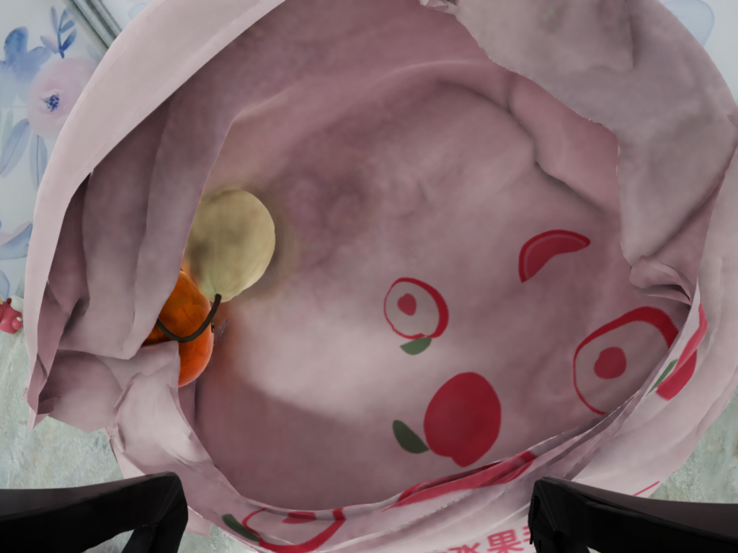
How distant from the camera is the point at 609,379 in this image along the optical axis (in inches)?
5.24

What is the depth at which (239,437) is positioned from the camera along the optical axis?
0.19m

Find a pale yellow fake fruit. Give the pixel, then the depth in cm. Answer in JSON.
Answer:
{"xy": [219, 235], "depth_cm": 17.6}

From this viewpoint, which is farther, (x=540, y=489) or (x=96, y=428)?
(x=96, y=428)

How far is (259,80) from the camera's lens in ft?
0.36

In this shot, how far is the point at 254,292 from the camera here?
224 millimetres

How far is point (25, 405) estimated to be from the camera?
0.783 feet

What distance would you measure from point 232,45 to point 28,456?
1.361 ft

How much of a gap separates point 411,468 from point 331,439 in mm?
46

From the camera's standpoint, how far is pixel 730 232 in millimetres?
79

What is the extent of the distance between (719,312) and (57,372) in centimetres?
28.2

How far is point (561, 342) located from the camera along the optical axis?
171mm

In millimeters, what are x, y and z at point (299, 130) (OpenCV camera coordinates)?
(-41, -85, 196)

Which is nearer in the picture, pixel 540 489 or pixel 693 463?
pixel 540 489

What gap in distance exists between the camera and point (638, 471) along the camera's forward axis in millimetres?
91

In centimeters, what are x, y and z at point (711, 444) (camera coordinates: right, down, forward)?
(20.8, 10.2, 13.0)

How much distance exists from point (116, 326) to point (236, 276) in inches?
2.59

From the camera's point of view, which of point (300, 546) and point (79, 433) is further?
point (79, 433)
